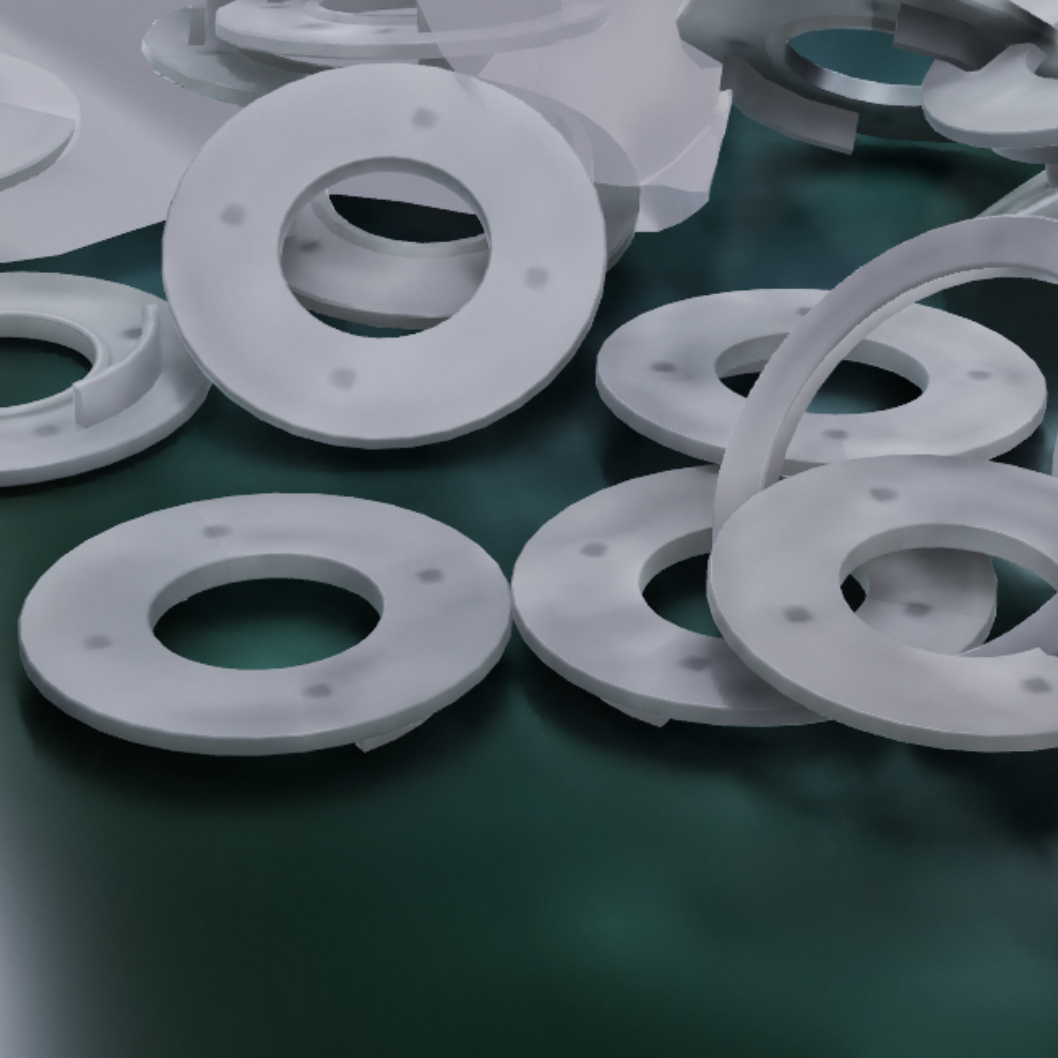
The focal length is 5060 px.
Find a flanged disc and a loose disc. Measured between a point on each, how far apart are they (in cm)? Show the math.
Flanged disc: at (890, 683), depth ≈ 44.9 cm
Loose disc: at (171, 703), depth ≈ 45.7 cm
Difference in the image plane ≈ 6.5 cm
Depth difference = 45.7 - 44.9 = 0.8 cm
Total distance = √(difference in the image plane² + depth difference²) = √(6.5² + 0.8²) = 6.5 cm
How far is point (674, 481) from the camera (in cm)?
49.5
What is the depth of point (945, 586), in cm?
47.7
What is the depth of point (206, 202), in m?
0.525
